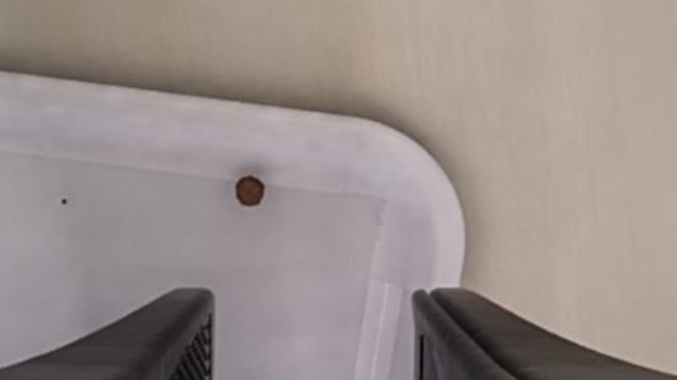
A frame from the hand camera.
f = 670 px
how much do we shift the wrist sideways to center the fingers on pixel (655, 234)
(in inches)
=> Maybe 3.5 in right.
Estimate the distance from the camera to pixel (655, 234). (in inches)
=> Depth: 6.9 in.
